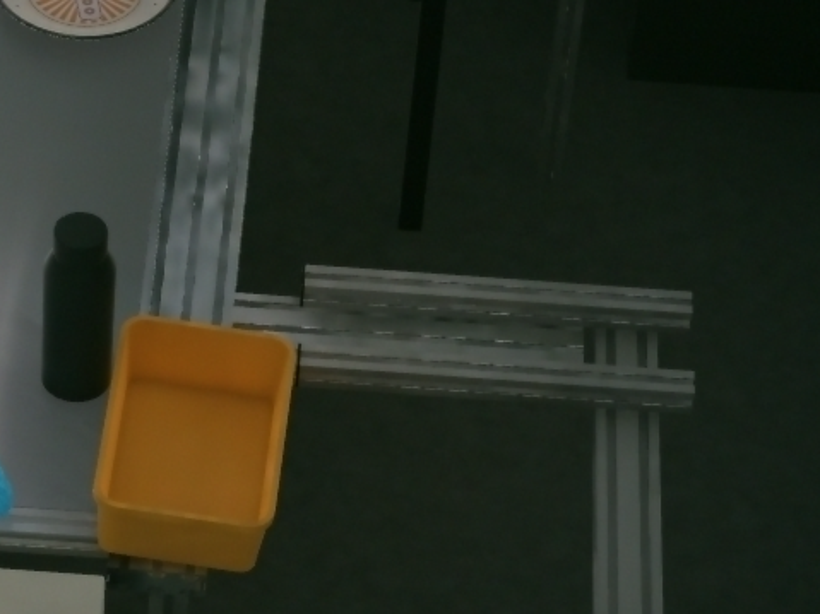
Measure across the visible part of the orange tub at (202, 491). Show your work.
Physical size ≈ 16.4 cm
Edges: (102, 429), (282, 457)
Size in pixels = √((282 − 102)² + (457 − 429)²) = 182 px
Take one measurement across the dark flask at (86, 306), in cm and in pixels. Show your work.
Physical size ≈ 6.6 cm
Edges: (43, 306), (114, 307)
Size in pixels = √((114 − 43)² + (307 − 306)²) = 71 px
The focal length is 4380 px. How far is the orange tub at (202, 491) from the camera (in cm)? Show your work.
Depth = focal length × physical size / size in pixels = 4380 × 16.4 / 182 = 394.7 cm
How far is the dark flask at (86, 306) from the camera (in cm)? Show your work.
Depth = focal length × physical size / size in pixels = 4380 × 6.6 / 71 = 407.2 cm
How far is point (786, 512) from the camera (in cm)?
508.9
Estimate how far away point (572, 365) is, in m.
4.12
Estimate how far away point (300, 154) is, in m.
5.48
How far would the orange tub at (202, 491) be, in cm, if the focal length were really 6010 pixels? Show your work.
Depth = focal length × physical size / size in pixels = 6010 × 16.4 / 182 = 541.6 cm
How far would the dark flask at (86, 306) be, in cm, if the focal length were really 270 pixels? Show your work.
Depth = focal length × physical size / size in pixels = 270 × 6.6 / 71 = 25.1 cm
